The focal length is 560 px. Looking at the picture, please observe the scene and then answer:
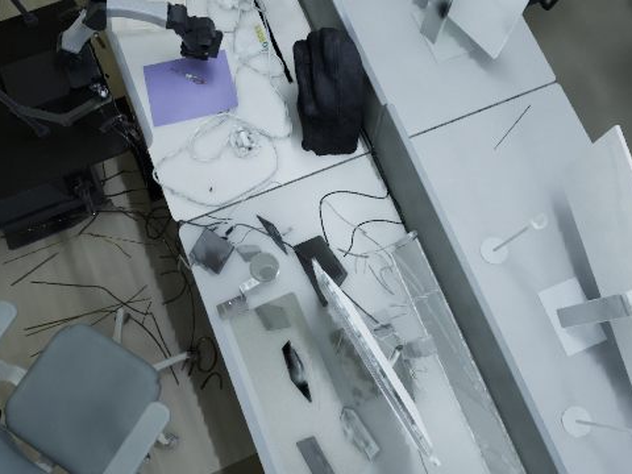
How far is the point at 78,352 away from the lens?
2198mm

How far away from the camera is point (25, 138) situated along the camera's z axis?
2.080 meters

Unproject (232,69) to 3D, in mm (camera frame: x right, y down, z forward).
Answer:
(-321, -647, 2170)

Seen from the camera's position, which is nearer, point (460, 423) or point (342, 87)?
point (342, 87)

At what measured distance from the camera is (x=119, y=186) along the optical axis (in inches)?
110.97

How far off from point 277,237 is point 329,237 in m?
0.191

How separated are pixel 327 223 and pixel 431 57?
0.787 m

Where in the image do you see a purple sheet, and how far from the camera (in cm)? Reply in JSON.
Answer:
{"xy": [165, 103], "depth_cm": 213.5}

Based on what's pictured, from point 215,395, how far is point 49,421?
0.702 metres

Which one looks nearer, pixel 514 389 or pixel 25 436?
pixel 514 389

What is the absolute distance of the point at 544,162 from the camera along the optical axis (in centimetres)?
208.0

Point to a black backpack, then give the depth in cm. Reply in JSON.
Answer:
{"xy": [316, 67], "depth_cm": 171.2}

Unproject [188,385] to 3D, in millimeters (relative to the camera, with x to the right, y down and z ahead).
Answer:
(-583, 682, 2598)

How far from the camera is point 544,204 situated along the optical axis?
80.42 inches

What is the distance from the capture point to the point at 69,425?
2.136 metres

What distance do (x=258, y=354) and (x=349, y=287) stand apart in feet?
1.278

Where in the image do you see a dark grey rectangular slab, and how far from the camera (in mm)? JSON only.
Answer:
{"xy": [319, 464], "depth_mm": 1832}

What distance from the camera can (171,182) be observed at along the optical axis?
2.066 m

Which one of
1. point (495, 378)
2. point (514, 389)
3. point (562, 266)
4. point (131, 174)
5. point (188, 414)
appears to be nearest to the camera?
point (514, 389)

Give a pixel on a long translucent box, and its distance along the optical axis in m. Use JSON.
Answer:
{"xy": [418, 278], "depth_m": 1.931}

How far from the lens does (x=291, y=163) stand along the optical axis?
6.828 feet

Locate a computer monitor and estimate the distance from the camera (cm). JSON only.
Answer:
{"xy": [394, 387], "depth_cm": 144.9}
